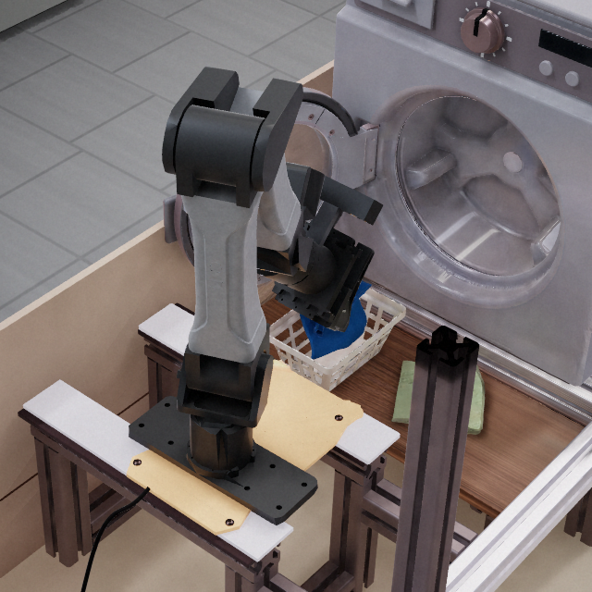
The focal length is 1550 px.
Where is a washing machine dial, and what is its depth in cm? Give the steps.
Position in the image: (487, 36)
Edges: (482, 7), (482, 52)
Apparent size = 52 - 7 = 45 px
Real size ≈ 4.7 cm
Distance = focal length × real size / apparent size = 1550 × 4.7 / 45 = 161.9 cm
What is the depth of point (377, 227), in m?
1.86
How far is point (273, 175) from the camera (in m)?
1.34
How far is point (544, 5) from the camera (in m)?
1.56
